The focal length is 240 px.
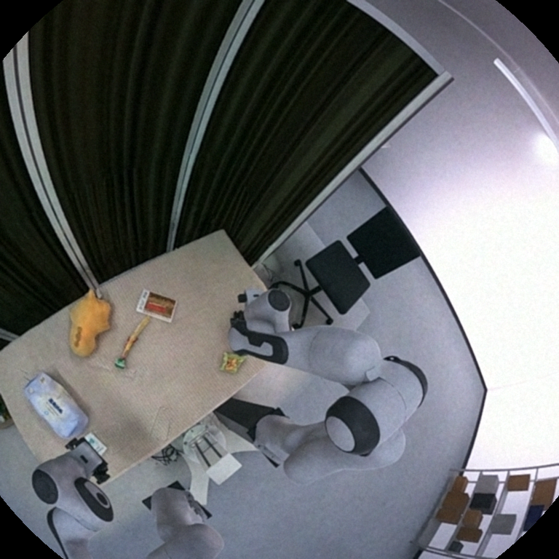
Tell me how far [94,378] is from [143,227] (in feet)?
2.508

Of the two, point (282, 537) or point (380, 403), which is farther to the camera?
point (282, 537)

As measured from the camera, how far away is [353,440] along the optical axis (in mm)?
288

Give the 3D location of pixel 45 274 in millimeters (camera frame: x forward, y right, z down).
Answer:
(724, -1036, -21)

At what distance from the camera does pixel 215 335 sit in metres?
0.891

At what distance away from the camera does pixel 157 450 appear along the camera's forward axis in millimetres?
641

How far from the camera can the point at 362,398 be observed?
326 mm

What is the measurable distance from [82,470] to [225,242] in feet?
3.250

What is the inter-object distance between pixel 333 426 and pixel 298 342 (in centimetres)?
19.0

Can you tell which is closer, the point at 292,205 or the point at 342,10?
the point at 342,10

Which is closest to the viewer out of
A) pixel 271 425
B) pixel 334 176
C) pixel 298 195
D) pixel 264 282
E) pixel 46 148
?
pixel 46 148

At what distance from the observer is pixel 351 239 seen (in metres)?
1.725

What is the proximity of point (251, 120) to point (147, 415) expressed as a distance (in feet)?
3.530

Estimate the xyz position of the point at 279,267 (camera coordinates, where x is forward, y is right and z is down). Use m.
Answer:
(2.008, -0.003, -0.099)

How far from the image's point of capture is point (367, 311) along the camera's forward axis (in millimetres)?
2316

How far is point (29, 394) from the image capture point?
0.413 metres

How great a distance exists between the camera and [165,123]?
62.4 centimetres

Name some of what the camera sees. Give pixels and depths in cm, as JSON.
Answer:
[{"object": "long thin toy", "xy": [129, 342], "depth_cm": 71.7}, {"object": "chair", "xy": [344, 282], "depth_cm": 162.5}, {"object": "card", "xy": [153, 301], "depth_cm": 82.3}, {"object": "yellow plush toy", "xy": [91, 314], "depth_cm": 64.7}, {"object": "green snack wrapper", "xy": [233, 365], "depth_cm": 86.0}, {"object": "tissue pack", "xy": [40, 394], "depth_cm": 43.1}]
